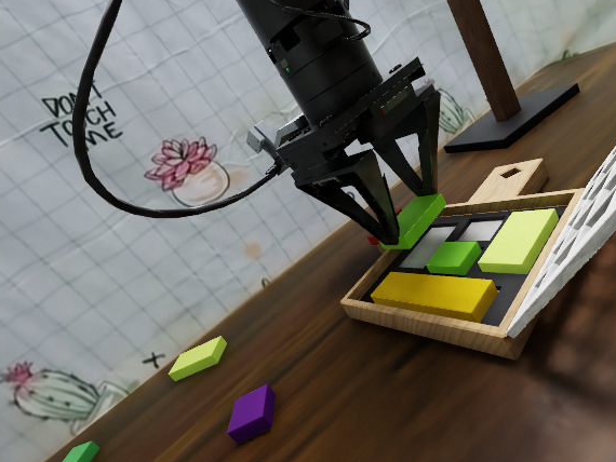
- Where along the depth axis is the purple square block near (253, 411), counting from the camera? Answer in centimetres. Answer in a sentence.
- It's roughly 22.7 centimeters from the lens.
- Could you estimate how far the green rectangular block near (407, 218) is from the camera? Answer in centimetres. Tell me briefly.
- 26.7 centimeters or so.
- Determine whether the green square block near (454, 259) or the stand near (519, 122) is closer to the camera. Tell me briefly.
- Closer: the green square block
